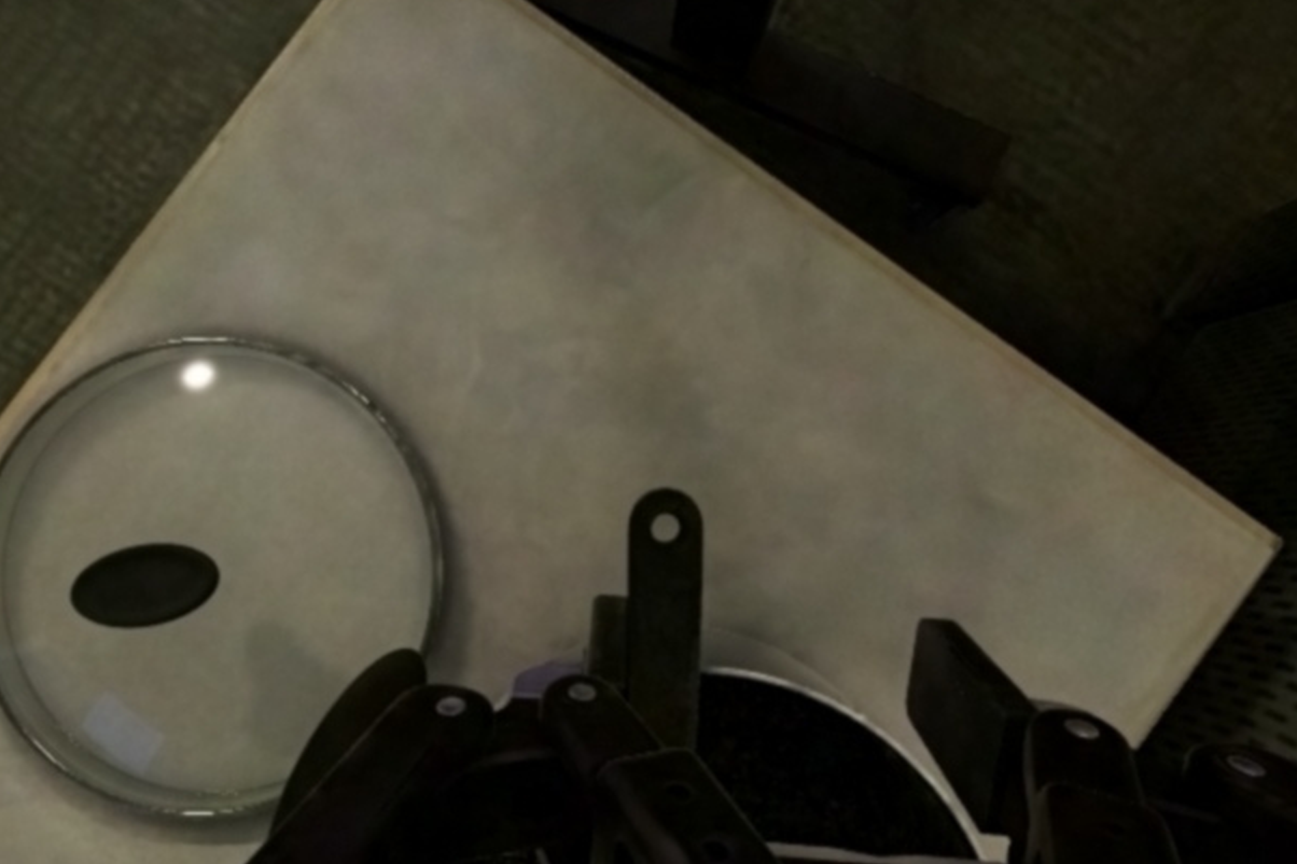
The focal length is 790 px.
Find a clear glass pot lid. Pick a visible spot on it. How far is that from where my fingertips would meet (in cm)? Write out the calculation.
Where the fingertips would meet: pixel (766, 641), depth ≈ 16.5 cm
Clear glass pot lid: pixel (171, 677), depth ≈ 36.5 cm
Ahead = object depth - fingertip depth = 36.5 - 16.5 = 20.0 cm
Right of the fingertips ≈ -23.2 cm
Down from the fingertips ≈ 6.5 cm
Distance = √(ahead² + right² + down²) = √(20.0² + (-23.2)² + 6.5²) = 31.3 cm
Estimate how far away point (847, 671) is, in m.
0.391
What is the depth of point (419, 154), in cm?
41.0
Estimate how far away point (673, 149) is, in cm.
40.7
